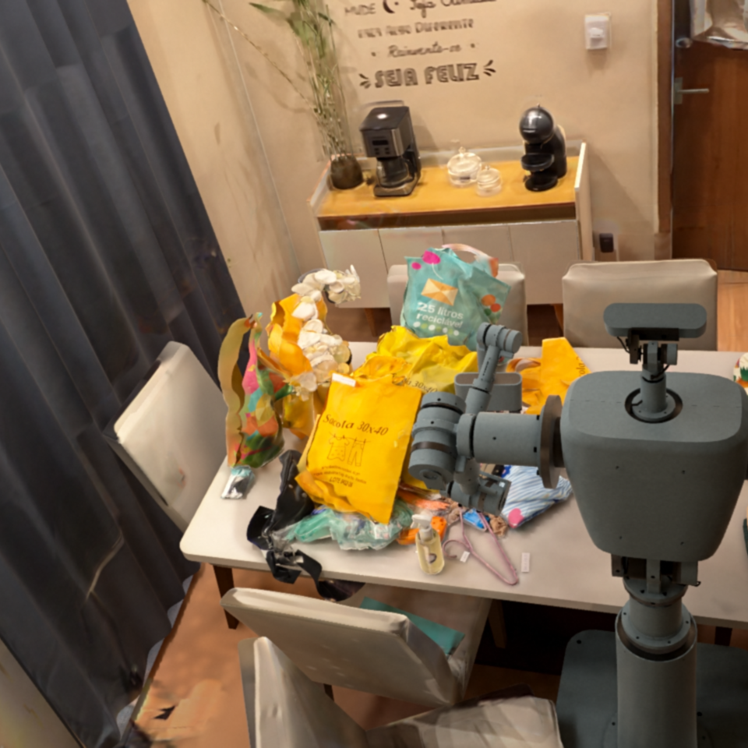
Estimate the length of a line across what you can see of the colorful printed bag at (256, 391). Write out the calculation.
Real size ≈ 41.6 cm
Opposite edges: (248, 317), (264, 465)
Apparent size = √((264 - 248)² + (465 - 317)²) = 149 px
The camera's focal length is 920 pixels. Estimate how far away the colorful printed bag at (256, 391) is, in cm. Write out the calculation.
Depth = focal length · real size / apparent size = 920 · 41.6 / 149 = 256.9 cm
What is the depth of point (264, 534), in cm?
234.8
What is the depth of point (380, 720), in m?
2.798
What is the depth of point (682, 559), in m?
1.597
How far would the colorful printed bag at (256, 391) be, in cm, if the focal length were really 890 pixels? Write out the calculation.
Depth = focal length · real size / apparent size = 890 · 41.6 / 149 = 248.5 cm
